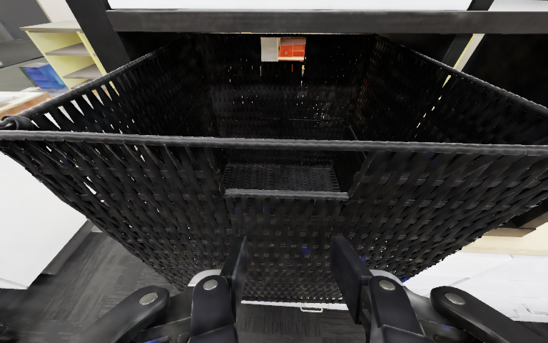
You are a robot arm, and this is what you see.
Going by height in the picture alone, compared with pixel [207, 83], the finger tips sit lower.
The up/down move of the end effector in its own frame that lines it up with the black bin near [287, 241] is 2.2 centimeters down.
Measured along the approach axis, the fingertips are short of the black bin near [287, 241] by 5.0 centimeters.
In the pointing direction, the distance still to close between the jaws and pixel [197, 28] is 8.8 centimeters.
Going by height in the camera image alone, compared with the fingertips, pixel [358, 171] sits higher.
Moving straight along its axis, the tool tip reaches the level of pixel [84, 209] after 2.7 centimeters.
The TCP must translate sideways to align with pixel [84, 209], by 15.3 centimeters left.
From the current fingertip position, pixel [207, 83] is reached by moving 14.5 centimeters left, 19.2 centimeters up and 28.9 centimeters forward.
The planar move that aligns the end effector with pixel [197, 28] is 8.4 centimeters left and 17.7 centimeters up.
